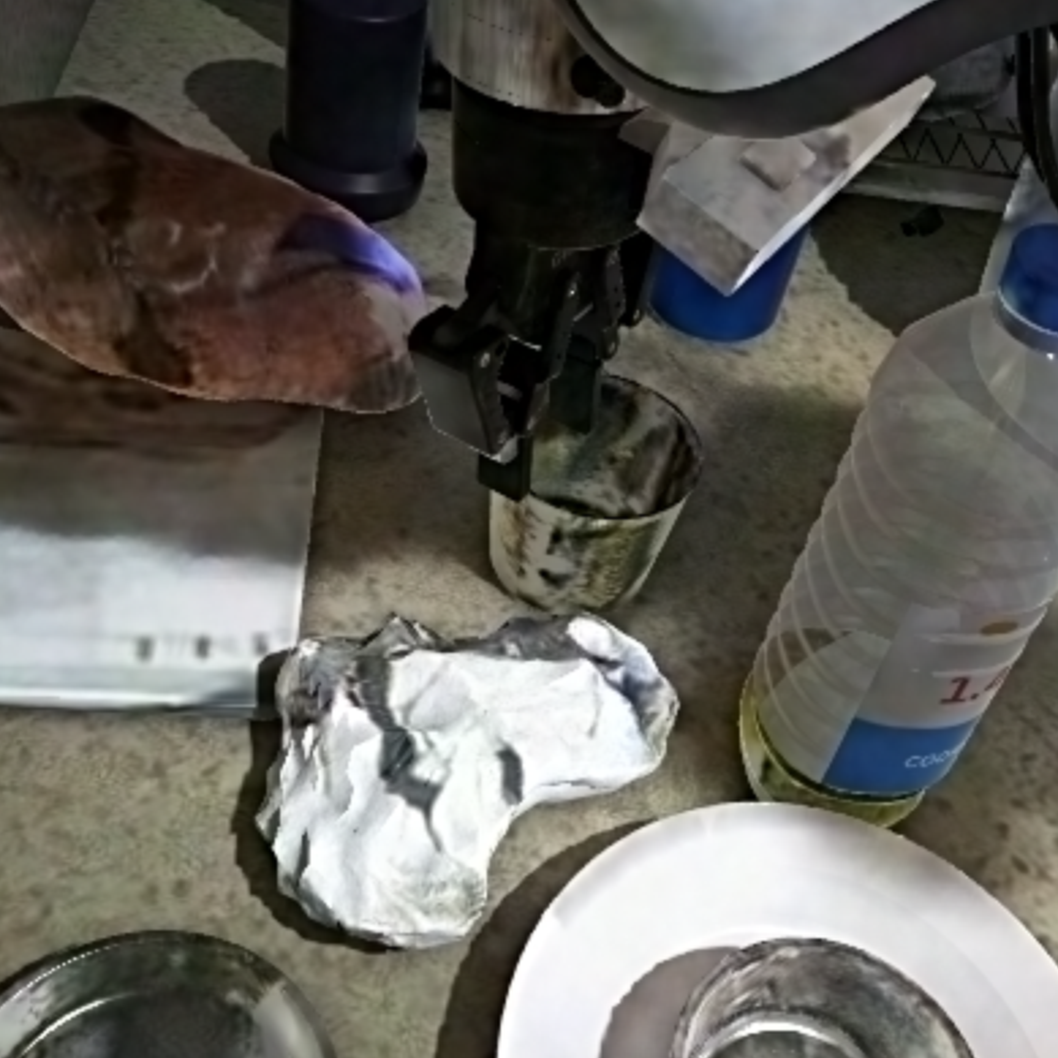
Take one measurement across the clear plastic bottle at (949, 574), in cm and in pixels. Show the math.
Physical size ≈ 9.1 cm
Edges: (818, 519), (1044, 614)
Apparent size = √((1044 − 818)² + (614 − 519)²) = 245 px
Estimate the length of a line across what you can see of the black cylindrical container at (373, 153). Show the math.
Physical size ≈ 8.3 cm
Edges: (285, 88), (421, 90)
Apparent size = √((421 − 285)² + (90 − 88)²) = 136 px
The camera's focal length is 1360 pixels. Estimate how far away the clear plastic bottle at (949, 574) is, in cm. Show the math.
Distance = focal length × physical size ÷ apparent size = 1360 × 9.1 ÷ 245 = 50.5 cm
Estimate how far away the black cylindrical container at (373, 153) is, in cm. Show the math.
Distance = focal length × physical size ÷ apparent size = 1360 × 8.3 ÷ 136 = 83.0 cm
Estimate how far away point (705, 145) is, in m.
0.392
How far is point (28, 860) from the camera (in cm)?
52.6
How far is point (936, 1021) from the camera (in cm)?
49.6
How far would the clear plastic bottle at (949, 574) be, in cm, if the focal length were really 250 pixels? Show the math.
Distance = focal length × physical size ÷ apparent size = 250 × 9.1 ÷ 245 = 9.3 cm
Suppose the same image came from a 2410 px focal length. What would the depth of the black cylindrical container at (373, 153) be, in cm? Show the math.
Distance = focal length × physical size ÷ apparent size = 2410 × 8.3 ÷ 136 = 147.1 cm
